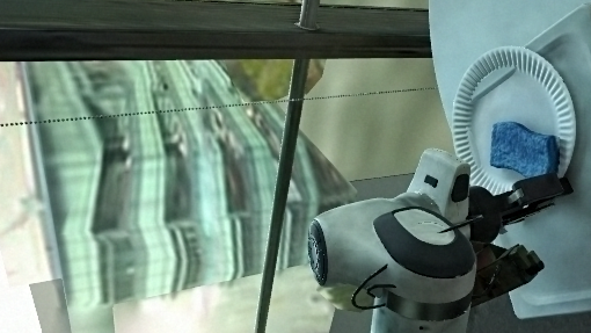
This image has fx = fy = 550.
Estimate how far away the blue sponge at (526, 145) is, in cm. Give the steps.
Real size ≈ 5.8 cm
Edges: (518, 172), (531, 131)
Size in pixels = √((531 - 518)² + (172 - 131)²) = 43 px
Depth = focal length · real size / size in pixels = 550 · 5.8 / 43 = 74.2 cm
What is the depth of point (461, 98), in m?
0.839
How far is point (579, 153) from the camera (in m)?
0.682
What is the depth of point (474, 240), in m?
0.642
